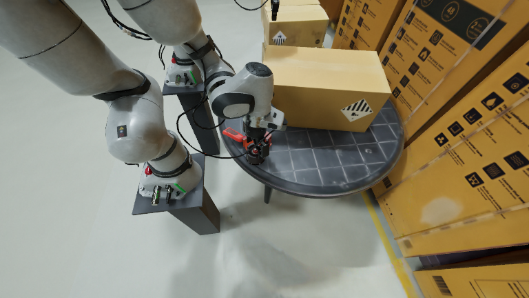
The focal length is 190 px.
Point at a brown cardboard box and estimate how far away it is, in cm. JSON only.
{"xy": [359, 81], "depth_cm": 74.6}
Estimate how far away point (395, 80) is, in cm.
101.1
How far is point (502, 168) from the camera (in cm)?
61.7
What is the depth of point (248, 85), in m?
0.476
